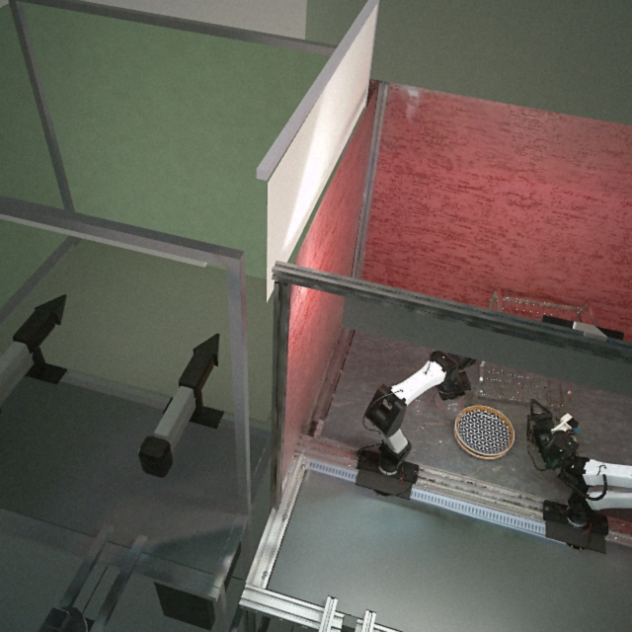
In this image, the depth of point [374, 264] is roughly two hundred fifty-two centimetres.
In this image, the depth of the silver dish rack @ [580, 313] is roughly two hundred eighteen centimetres.
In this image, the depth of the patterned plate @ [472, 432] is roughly two hundred nineteen centimetres.
